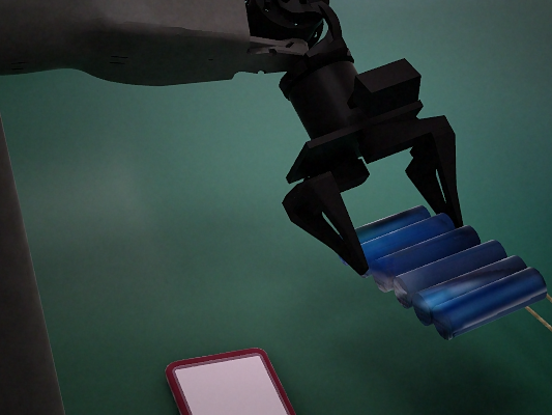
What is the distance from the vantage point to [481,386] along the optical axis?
1.094 metres

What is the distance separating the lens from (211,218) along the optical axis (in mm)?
1354

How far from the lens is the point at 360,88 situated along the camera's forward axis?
993 millimetres

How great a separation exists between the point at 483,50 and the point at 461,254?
0.657m

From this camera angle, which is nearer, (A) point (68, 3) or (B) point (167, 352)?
(A) point (68, 3)

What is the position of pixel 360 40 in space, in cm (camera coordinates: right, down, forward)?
(10.2, -20.0, 168.4)

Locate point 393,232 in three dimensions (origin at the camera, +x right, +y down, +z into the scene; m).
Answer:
(0.088, 0.019, 1.057)

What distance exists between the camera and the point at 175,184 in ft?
4.658

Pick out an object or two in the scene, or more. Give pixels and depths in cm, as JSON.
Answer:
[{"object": "blue battery pack", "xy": [445, 297], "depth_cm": 98.0}]

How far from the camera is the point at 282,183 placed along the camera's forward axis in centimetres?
140.2

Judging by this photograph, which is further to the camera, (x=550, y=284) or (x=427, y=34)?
(x=427, y=34)

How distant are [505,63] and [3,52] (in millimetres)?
741

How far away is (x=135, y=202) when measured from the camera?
4.575ft

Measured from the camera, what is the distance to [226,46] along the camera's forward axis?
3.470ft

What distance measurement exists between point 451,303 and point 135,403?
0.955 feet

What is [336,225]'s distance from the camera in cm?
103.2

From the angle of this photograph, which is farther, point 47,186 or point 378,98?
point 47,186

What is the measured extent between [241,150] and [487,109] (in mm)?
268
